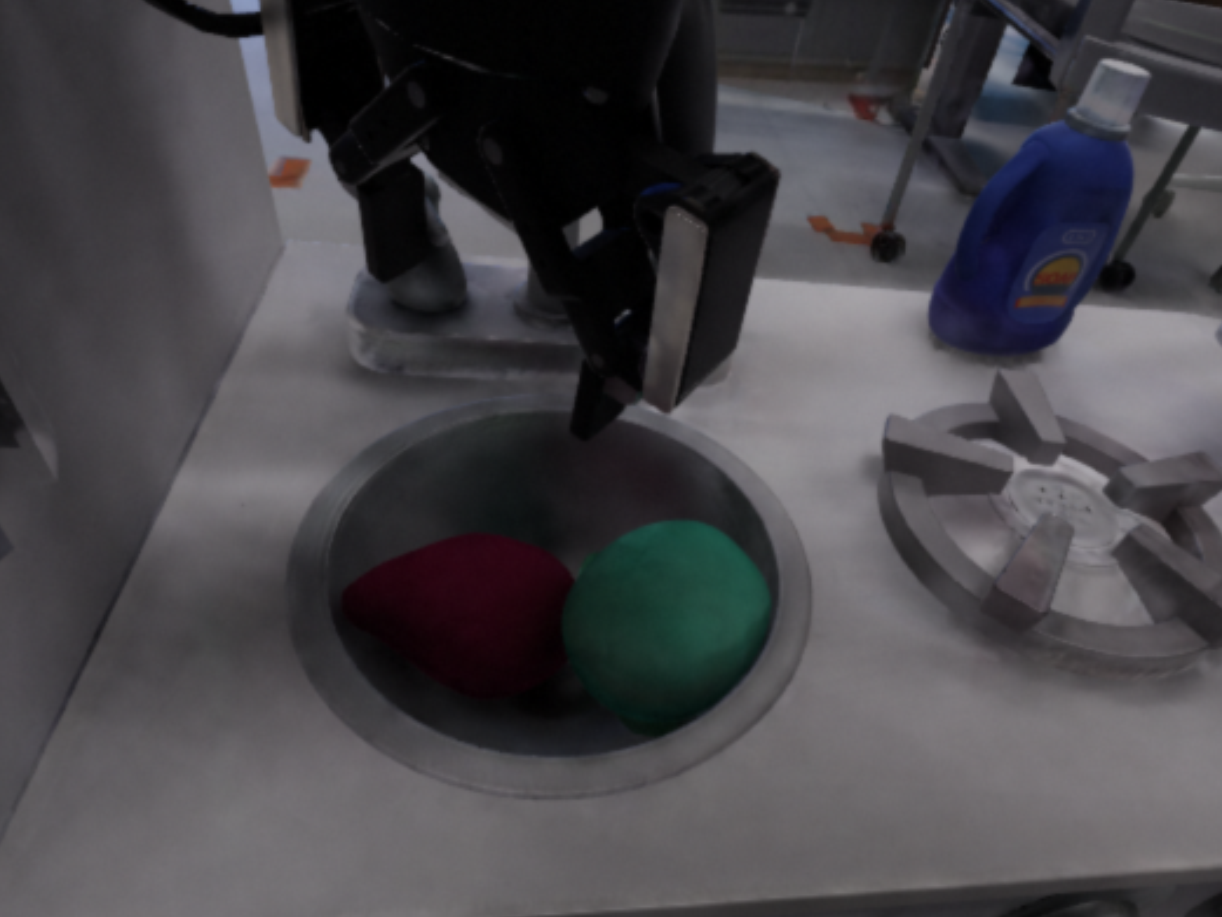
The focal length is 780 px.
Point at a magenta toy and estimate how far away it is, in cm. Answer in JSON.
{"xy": [477, 594], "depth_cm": 24.2}
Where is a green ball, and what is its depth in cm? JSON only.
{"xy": [632, 601], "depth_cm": 22.2}
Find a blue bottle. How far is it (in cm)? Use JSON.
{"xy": [1054, 249], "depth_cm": 33.9}
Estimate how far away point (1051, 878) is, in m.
0.201
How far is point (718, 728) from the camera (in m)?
0.216
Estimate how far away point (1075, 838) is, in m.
0.210
